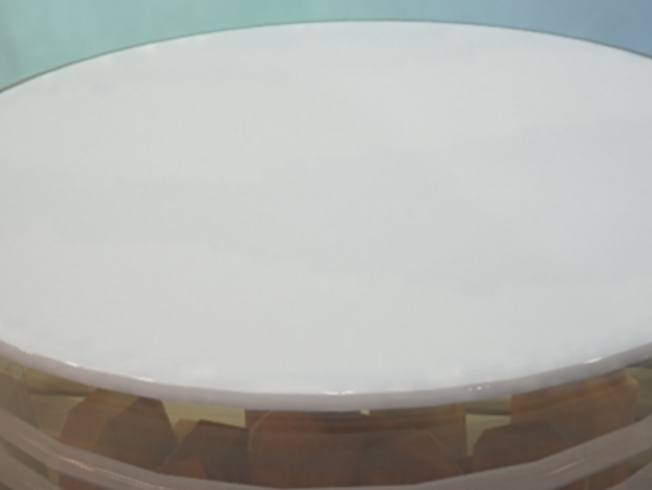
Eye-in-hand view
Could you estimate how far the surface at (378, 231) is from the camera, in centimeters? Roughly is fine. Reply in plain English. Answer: From the viewpoint of this photo, the surface at (378, 231) is 5 cm away.
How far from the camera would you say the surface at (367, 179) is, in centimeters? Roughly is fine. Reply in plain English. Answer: Measured from the camera, the surface at (367, 179) is 6 cm away.
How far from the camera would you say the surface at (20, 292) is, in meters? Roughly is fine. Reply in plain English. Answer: The z-distance from the camera to the surface at (20, 292) is 0.05 m.
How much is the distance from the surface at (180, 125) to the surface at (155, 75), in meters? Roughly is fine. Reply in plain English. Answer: The surface at (155, 75) lies at a distance from the surface at (180, 125) of about 0.01 m.
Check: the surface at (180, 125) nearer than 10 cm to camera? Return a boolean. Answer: True
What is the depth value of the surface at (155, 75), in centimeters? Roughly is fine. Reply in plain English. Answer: From where the picture was taken, the surface at (155, 75) is about 7 cm away.
